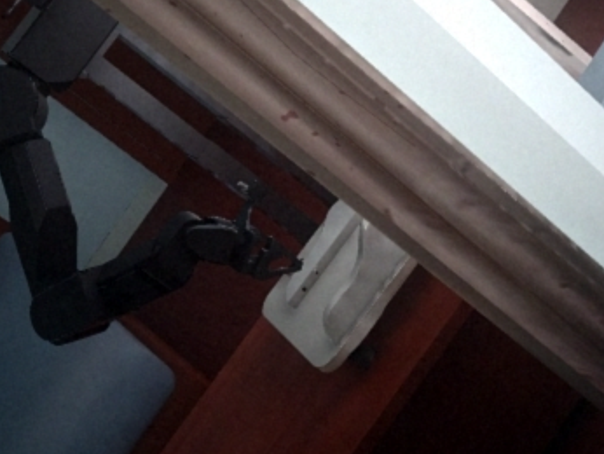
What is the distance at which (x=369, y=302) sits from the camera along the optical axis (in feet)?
5.614

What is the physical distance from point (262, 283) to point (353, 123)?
2434 mm

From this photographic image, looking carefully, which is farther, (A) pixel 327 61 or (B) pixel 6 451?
(B) pixel 6 451

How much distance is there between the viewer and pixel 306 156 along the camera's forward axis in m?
1.290

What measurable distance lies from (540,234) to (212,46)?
490 mm

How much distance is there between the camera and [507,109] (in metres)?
1.137

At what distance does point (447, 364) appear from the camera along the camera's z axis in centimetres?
172.6

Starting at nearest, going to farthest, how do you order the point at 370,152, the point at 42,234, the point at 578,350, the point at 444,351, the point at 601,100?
1. the point at 601,100
2. the point at 370,152
3. the point at 578,350
4. the point at 444,351
5. the point at 42,234

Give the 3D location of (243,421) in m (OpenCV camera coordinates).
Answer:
(-0.097, 0.322, 1.937)

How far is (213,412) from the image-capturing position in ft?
6.656

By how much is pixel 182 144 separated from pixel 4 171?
1.225ft

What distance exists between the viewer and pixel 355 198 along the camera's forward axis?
1327 mm

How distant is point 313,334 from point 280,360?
0.660 feet

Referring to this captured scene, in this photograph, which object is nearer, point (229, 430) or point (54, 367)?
point (229, 430)

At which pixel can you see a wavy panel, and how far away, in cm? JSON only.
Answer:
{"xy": [327, 243], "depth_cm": 186.9}

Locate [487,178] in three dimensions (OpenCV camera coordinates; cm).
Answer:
(22.4, -5.8, 140.3)

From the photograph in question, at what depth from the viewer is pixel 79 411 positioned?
3.001 m

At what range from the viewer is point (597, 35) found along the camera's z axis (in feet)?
10.268
